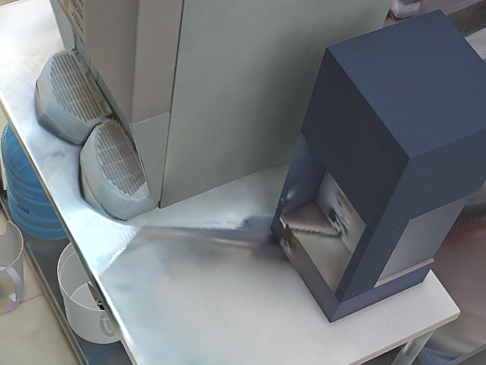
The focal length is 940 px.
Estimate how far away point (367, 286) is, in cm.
191.2
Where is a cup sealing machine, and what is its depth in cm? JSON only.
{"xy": [371, 169], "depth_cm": 161.8}
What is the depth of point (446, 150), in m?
1.542
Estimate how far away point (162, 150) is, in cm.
190.3
